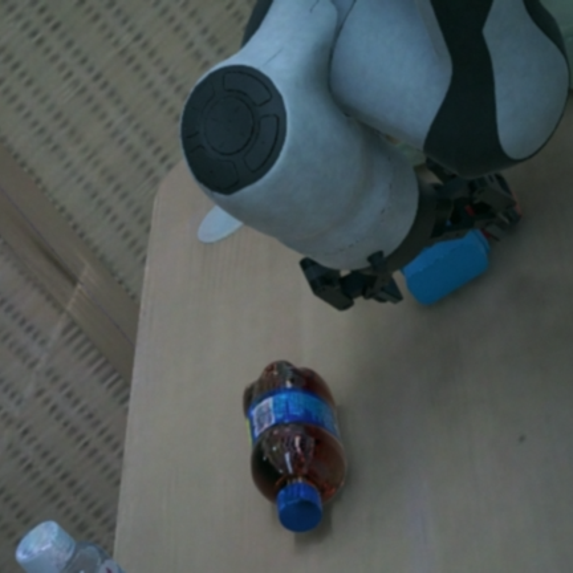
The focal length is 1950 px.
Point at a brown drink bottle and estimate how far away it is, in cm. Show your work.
Pixel: (300, 442)
Edge pixels: (249, 439), (338, 428)
Size in the image = √((338 − 249)² + (439 − 428)²) = 90 px
Actual size ≈ 6.2 cm
Distance from the camera = focal length × actual size ÷ size in the image = 1950 × 6.2 ÷ 90 = 134.3 cm
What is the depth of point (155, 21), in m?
2.13
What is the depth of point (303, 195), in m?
1.09
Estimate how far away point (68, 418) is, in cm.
218.9
